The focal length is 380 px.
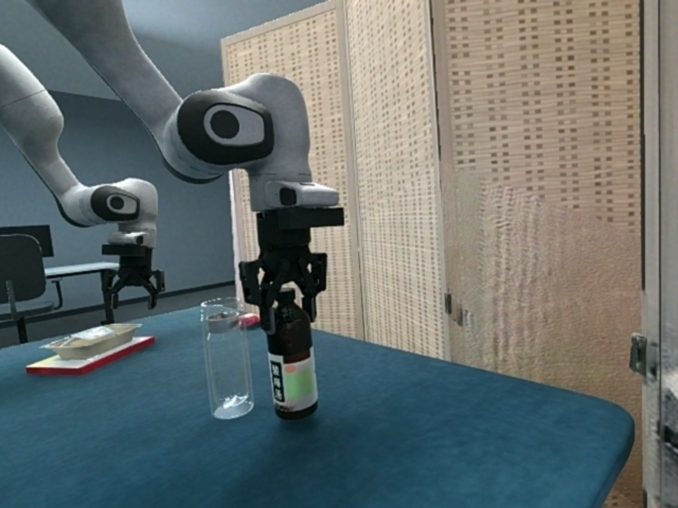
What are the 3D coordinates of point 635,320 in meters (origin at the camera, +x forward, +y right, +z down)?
(0.747, 0.606, 0.136)

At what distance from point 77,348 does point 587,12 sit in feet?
4.193

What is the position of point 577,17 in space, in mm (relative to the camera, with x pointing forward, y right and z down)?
(705, 458, -453)

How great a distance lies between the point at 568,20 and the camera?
70.7cm

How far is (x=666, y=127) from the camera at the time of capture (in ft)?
1.223

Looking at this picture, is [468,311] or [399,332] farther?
[399,332]

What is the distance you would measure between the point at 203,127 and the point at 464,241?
53.2cm

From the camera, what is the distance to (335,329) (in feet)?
4.315

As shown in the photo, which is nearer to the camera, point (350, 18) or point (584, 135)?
point (584, 135)

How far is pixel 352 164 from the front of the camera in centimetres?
121.1

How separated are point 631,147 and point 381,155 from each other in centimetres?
54.6

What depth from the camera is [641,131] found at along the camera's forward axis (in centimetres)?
39.1

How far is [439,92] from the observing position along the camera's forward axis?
73.8cm

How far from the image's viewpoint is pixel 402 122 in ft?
2.904

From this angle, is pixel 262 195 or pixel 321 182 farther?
pixel 321 182

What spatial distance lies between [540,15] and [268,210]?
2.162 feet

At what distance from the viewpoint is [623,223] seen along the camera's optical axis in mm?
730
